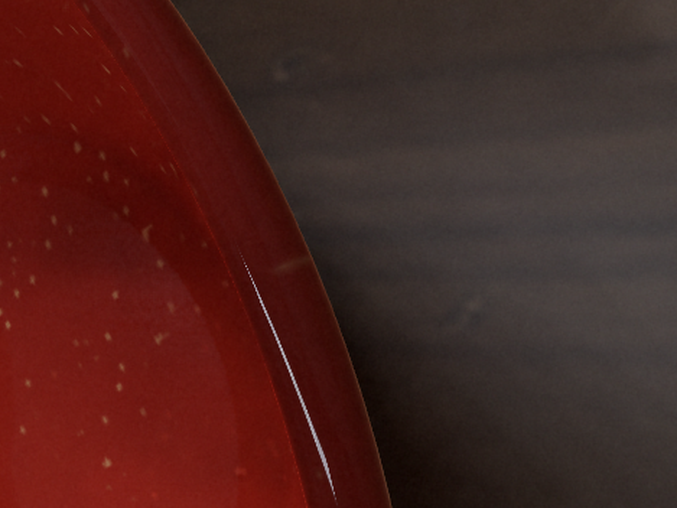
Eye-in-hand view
Q: How far into the scene is the surface at [205, 45], counting from the camera? I need it in cm.
A: 13.4
Q: How far into the scene is the surface at [162, 224], counting from the camera? I need it in cm.
A: 13.7
Q: How far into the scene is the surface at [113, 440], counting from the camera? I need it in cm.
A: 14.7
Q: How far into the scene is the surface at [7, 116], counting from the camera? I need it in cm.
A: 14.5
Q: How far into the scene is the surface at [178, 308], counting from the camera? I need it in cm.
A: 13.8
Q: How far into the scene is the surface at [422, 433], counting from the camera? I need it in cm.
A: 12.7
